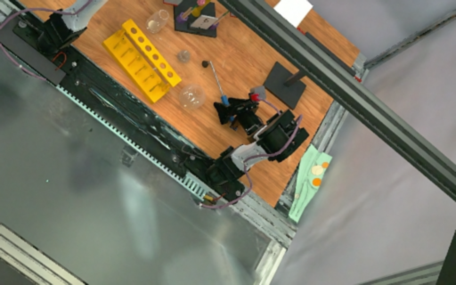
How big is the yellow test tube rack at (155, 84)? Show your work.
Real span ≈ 22.8 cm
Edge pixels: (116, 32), (166, 92)
Span in the image = √((166 - 116)² + (92 - 32)²) = 78 px
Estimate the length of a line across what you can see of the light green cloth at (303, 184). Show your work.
Real span ≈ 7.5 cm
Edge pixels: (295, 181), (317, 190)
Span in the image = √((317 - 295)² + (190 - 181)²) = 24 px
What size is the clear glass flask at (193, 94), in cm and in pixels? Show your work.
Real span ≈ 7.9 cm
Edge pixels: (183, 105), (201, 87)
Span in the image = √((201 - 183)² + (105 - 87)²) = 25 px
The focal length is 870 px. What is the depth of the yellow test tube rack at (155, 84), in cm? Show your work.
Depth = focal length · real span / span in the image = 870 · 22.8 / 78 = 254.3 cm
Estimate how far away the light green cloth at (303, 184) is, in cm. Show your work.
Depth = focal length · real span / span in the image = 870 · 7.5 / 24 = 271.9 cm
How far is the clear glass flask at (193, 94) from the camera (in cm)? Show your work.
Depth = focal length · real span / span in the image = 870 · 7.9 / 25 = 274.9 cm
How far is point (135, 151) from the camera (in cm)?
246.2
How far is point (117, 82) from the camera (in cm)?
251.3
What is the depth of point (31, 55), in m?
2.383
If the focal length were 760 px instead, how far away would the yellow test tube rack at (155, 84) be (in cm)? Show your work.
Depth = focal length · real span / span in the image = 760 · 22.8 / 78 = 222.2 cm
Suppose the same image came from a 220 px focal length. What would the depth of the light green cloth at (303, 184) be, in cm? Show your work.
Depth = focal length · real span / span in the image = 220 · 7.5 / 24 = 68.8 cm
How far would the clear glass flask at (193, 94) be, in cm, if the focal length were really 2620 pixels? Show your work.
Depth = focal length · real span / span in the image = 2620 · 7.9 / 25 = 827.9 cm
